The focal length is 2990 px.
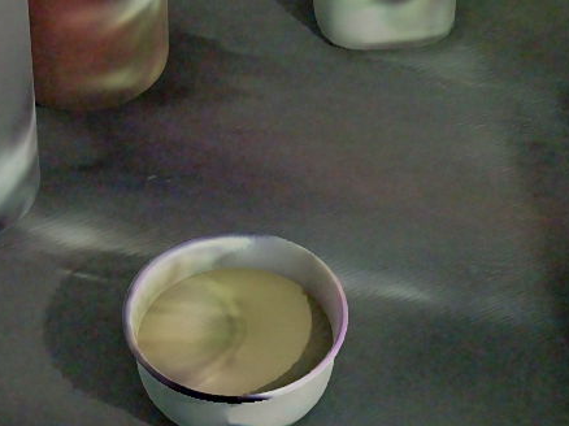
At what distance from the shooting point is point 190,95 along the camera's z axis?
171.8 cm

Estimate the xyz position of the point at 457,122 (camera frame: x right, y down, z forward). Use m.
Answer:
(0.099, -0.052, 1.706)

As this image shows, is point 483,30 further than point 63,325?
Yes

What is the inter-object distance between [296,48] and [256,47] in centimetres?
2.4

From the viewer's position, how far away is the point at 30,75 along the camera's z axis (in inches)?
62.81

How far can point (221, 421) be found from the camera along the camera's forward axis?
4.971 feet

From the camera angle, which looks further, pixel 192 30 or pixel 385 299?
pixel 192 30

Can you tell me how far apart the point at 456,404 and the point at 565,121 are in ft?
0.724

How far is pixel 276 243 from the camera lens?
1.567m

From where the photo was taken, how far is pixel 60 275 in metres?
1.623

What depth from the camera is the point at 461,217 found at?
165.6 centimetres

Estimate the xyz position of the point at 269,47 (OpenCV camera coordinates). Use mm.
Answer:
(-9, -97, 1746)

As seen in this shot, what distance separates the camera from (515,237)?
1.646m

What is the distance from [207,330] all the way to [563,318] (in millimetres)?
199

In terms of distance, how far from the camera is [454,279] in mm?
1624

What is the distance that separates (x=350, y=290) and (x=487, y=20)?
0.229 metres
